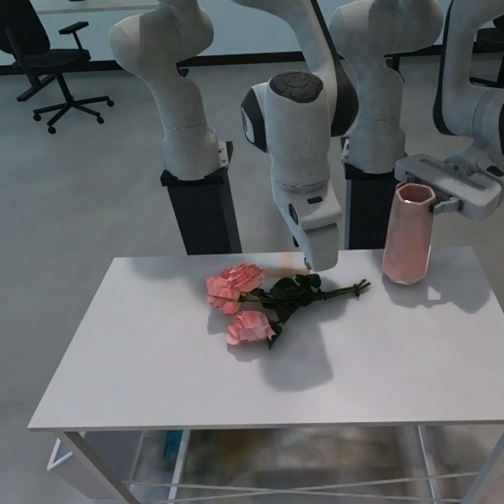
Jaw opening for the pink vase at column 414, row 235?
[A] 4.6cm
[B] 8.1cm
B
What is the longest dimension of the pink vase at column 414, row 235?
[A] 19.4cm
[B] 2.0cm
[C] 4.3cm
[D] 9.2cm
A
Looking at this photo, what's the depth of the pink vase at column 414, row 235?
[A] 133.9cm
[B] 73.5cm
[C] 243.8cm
B
